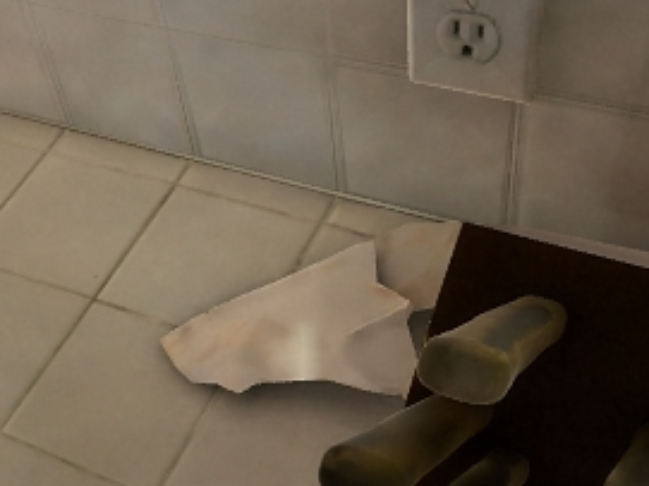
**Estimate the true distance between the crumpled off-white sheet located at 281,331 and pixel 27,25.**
292 mm

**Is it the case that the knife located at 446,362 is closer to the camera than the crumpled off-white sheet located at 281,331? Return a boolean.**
true

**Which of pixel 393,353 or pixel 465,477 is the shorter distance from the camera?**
pixel 465,477

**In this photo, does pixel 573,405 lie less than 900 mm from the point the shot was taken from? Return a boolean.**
true

